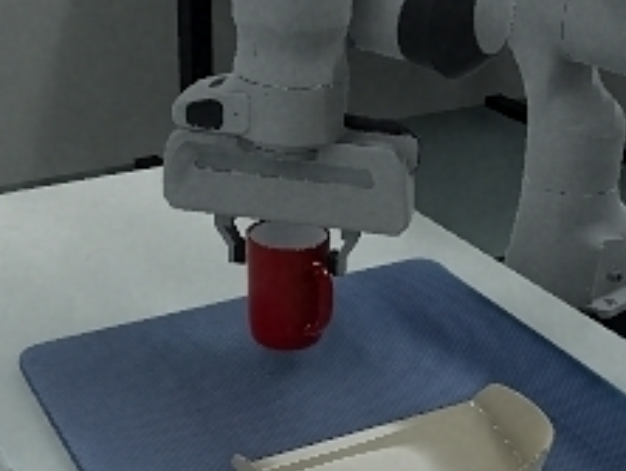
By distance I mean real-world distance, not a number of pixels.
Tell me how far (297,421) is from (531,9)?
565mm

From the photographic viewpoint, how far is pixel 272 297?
3.148 feet

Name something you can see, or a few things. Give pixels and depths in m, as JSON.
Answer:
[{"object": "beige dustpan", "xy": [503, 449], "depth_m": 0.899}, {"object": "red cup", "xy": [280, 277], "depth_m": 0.949}]

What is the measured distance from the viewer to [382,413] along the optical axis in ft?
3.112

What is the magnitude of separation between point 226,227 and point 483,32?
0.266 meters

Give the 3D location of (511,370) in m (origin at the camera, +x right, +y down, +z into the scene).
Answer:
(0.173, 0.118, 1.012)

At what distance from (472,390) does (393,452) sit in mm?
121

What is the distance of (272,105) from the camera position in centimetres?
88.0

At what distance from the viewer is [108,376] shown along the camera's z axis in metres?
0.994

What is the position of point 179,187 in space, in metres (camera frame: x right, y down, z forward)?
(-0.106, -0.038, 0.955)

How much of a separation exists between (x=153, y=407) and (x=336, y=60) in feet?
1.024

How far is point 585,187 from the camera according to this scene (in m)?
1.293

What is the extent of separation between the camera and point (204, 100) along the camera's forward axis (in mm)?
905

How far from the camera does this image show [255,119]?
891 mm

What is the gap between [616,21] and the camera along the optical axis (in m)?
1.186
